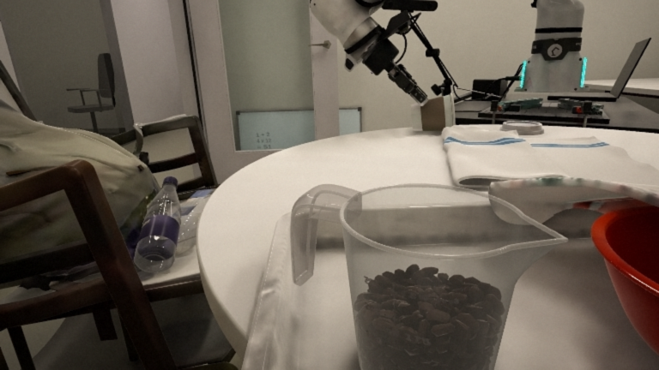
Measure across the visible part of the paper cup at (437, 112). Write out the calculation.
Physical size ≈ 9.3 cm
Opposite edges: (411, 115), (454, 111)
Apparent size = √((454 − 411)² + (115 − 111)²) = 43 px
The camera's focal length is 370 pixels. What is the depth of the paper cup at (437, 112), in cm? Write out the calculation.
Depth = focal length × physical size / apparent size = 370 × 9.3 / 43 = 80.0 cm
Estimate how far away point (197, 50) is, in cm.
236.1
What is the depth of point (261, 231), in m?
0.372
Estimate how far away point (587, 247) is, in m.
0.310
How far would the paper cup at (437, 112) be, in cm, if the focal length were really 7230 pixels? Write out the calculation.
Depth = focal length × physical size / apparent size = 7230 × 9.3 / 43 = 1563.7 cm
